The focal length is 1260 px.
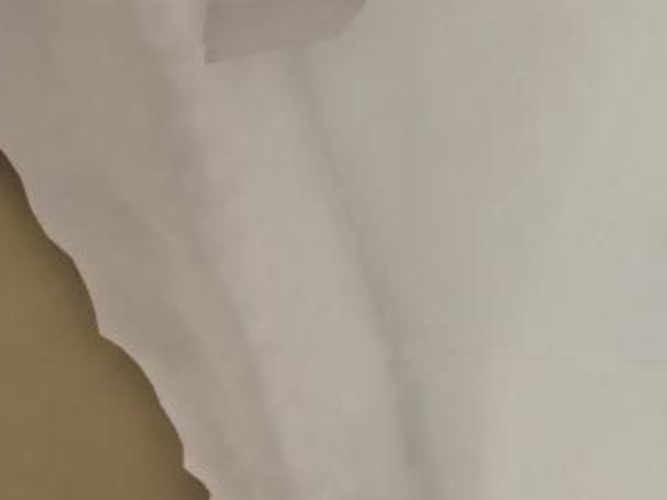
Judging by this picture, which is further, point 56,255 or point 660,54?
point 56,255

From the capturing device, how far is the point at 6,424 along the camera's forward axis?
0.12m

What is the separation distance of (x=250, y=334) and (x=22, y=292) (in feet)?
0.12

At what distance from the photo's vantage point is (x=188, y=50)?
0.08 m

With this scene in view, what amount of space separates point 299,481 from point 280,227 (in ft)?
0.06

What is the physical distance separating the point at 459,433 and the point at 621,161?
0.03m

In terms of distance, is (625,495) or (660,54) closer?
(660,54)

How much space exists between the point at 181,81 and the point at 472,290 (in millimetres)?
32

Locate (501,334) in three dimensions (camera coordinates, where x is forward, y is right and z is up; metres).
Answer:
(0.098, 0.013, -0.007)

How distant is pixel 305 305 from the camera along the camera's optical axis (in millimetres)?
90

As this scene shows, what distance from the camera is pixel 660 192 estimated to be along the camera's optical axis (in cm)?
9.1

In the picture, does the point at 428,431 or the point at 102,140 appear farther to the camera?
the point at 428,431

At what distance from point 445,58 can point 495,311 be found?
0.02 meters

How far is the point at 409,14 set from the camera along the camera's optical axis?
0.09 meters

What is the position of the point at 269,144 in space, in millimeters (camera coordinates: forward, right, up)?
(86, -4, 7)

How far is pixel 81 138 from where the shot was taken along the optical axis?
8.7 cm

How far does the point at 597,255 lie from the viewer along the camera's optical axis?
9.4cm

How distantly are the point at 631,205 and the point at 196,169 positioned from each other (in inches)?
1.33

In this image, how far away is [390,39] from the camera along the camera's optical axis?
0.282 feet

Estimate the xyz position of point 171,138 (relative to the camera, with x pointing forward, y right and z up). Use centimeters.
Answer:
(7.6, -1.0, 0.7)

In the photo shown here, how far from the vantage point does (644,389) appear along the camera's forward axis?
0.330 feet
